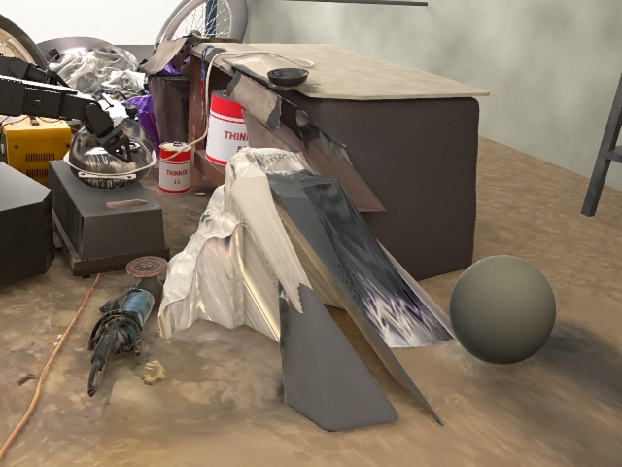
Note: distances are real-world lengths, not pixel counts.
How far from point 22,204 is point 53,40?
1.82m

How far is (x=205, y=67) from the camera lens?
2.51 metres

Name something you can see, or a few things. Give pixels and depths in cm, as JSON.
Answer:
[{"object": "tan scrap", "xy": [151, 368], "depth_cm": 160.0}, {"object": "dark slanted sheet", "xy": [400, 312], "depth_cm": 181.0}, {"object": "blue angle grinder", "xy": [142, 298], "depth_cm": 174.4}, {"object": "grey angular sheet", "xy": [329, 373], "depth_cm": 151.1}]

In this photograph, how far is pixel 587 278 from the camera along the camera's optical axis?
231.1cm

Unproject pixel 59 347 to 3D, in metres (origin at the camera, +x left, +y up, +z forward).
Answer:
(0.591, -0.269, 1.629)

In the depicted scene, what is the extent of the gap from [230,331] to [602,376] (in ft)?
3.16

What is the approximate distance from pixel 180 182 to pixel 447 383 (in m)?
1.34

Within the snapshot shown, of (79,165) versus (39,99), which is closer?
(39,99)

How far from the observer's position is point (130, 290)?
174.5cm

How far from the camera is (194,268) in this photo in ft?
5.77

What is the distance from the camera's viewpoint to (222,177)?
2424 millimetres

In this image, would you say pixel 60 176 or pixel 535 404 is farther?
pixel 60 176

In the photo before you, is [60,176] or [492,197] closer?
[60,176]

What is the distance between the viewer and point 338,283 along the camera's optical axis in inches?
63.04

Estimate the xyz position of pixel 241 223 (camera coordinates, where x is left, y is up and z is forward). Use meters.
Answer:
(0.169, 0.025, 1.685)

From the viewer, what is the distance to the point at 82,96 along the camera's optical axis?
1.78m

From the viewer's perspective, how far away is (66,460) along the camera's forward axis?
1317 millimetres

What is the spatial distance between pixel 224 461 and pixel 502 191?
6.742 feet
